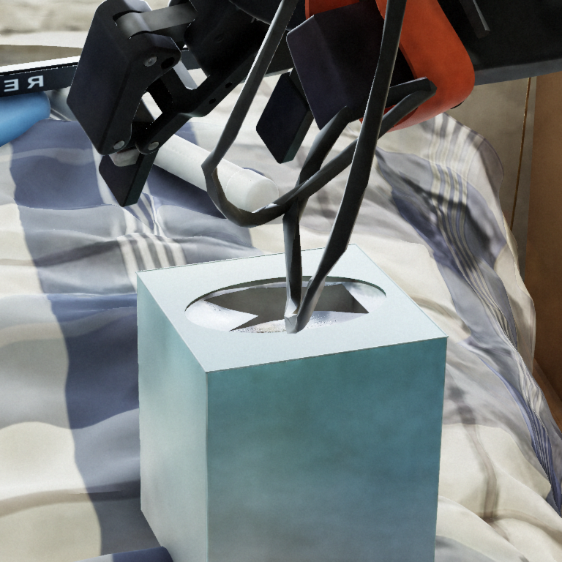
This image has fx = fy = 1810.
Input: How far does the camera sit from the spot at pixel (489, 514) in cm? No need to be exact. Leave out the unit.
Output: 99
Input: Checking: how far is the spot at pixel (297, 476) from my camera right now in cm? No need to be exact. Leave out the unit.
Output: 79
Input: Find the depth of the spot at pixel (120, 539). [cm] No need to be exact. Leave out the unit.
Output: 93
